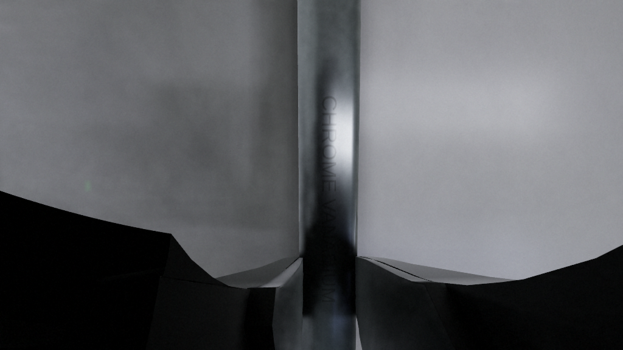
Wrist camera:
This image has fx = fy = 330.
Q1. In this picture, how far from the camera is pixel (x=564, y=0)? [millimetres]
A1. 117 mm

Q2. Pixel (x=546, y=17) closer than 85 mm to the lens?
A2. no

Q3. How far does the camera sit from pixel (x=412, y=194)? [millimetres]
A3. 128 mm

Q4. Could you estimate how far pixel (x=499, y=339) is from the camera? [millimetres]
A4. 30 mm

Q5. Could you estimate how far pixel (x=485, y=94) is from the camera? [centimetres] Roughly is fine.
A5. 12 cm

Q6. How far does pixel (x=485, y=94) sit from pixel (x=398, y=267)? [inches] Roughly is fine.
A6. 4 in

